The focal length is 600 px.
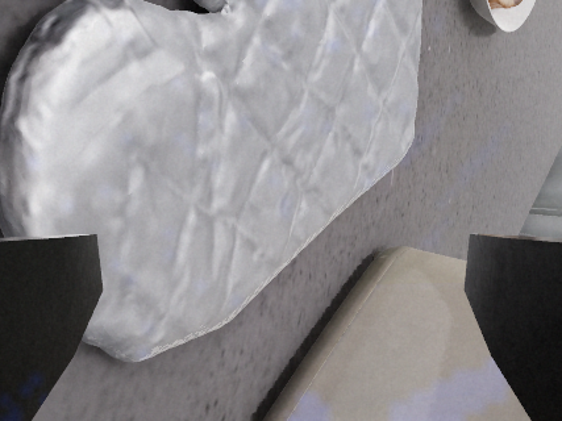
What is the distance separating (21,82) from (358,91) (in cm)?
17.2

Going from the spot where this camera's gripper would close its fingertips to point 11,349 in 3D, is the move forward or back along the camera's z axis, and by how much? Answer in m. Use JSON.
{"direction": "back", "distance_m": 0.025}

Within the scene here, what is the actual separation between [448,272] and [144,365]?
0.183m

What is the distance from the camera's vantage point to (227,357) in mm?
273

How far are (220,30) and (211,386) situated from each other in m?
0.154

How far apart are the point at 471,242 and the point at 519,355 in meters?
0.022

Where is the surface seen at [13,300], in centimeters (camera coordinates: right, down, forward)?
(-3.2, 1.1, 7.1)

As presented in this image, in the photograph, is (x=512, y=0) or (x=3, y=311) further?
(x=512, y=0)

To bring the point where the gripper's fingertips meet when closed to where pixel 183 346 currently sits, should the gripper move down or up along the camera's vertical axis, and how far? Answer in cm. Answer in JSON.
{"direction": "down", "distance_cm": 4.9}

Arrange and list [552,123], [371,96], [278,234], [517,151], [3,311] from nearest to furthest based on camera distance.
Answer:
[3,311] → [278,234] → [371,96] → [517,151] → [552,123]

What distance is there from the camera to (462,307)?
313 mm

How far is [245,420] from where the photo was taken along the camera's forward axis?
0.969ft

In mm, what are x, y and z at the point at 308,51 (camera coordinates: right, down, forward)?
(11, -66, 247)

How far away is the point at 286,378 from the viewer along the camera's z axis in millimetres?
320

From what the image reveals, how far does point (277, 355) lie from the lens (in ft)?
1.010

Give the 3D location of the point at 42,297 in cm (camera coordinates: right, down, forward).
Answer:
(-3.1, 1.1, 7.8)

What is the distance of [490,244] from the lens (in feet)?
0.279

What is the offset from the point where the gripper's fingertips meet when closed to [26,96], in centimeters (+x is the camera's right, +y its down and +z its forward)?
(-6.5, -3.6, 5.7)

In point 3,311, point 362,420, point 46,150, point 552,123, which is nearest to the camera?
point 3,311

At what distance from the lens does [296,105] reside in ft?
0.819

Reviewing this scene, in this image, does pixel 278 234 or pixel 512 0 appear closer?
pixel 278 234

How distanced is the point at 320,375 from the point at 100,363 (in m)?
0.125

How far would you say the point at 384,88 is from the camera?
0.311 m

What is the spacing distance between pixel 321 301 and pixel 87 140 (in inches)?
7.80

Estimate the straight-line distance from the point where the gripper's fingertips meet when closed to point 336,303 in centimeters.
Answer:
26.0

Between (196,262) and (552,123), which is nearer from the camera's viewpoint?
(196,262)

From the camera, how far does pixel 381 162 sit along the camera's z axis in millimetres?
321
